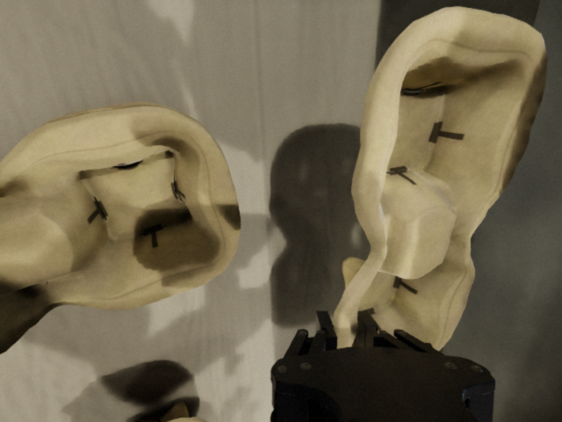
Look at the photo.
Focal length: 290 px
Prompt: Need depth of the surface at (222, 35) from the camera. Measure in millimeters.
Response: 209 millimeters.

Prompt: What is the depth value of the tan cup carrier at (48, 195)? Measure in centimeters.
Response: 14.7 centimeters.

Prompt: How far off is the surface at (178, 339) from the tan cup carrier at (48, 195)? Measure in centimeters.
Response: 20.1 centimeters.

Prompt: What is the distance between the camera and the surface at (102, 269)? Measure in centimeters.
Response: 17.4 centimeters.

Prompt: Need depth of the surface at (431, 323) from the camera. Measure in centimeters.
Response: 21.5 centimeters.

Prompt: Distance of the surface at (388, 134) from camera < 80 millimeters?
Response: Nope.

